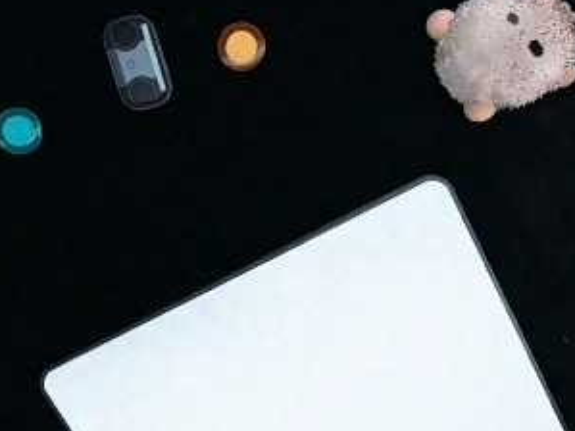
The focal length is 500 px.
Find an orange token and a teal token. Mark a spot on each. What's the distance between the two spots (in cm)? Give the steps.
Orange token: at (239, 37), depth ≈ 29.9 cm
Teal token: at (25, 127), depth ≈ 30.8 cm
Gap across the image ≈ 14.1 cm
Depth gap = 30.8 - 29.9 = 0.9 cm
Distance = √(gap across the image² + depth gap²) = √(14.1² + 0.9²) = 14.1 cm
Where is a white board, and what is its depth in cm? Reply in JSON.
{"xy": [237, 383], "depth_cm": 33.7}
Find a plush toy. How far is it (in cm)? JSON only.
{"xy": [481, 43], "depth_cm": 27.0}
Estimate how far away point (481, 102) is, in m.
0.28
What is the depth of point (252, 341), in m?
0.33
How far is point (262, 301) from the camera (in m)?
0.33
